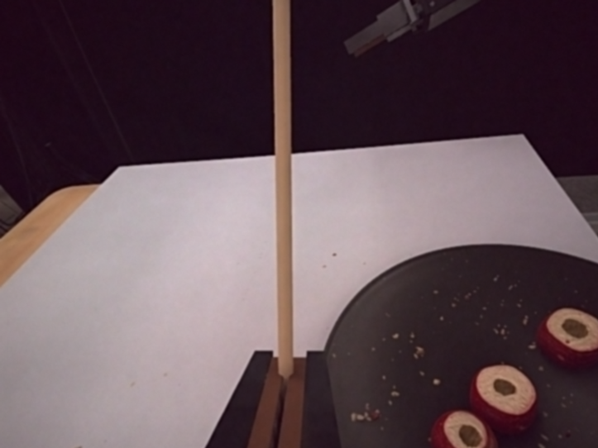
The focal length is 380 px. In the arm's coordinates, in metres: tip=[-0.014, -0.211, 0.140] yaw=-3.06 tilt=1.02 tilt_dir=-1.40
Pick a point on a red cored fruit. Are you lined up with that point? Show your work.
Red cored fruit: at (493, 386)
Spot straight below the gripper: below the picture
Error right in the picture: about 0.077 m
Error up in the picture: about 0.056 m
Picture right, in the arm's axes = (cos(yaw), sin(yaw)) = (cos(-3.06), sin(-3.06)) = (-0.997, -0.082)
Picture up, in the arm's axes = (-sin(yaw), cos(yaw)) = (0.082, -0.997)
Move = error right * picture right + error up * picture up = 0.077 * (-0.997, -0.082) + 0.056 * (0.082, -0.997) = (-0.072, -0.062) m
Goal = tip + move = (-0.014, -0.211) + (-0.072, -0.062) = (-0.086, -0.273) m
Distance to move = sqrt((-0.072)^2 + (-0.062)^2) = 0.095 m
Lined up (within 0.02 m)? 0.095 >= 0.02, so no
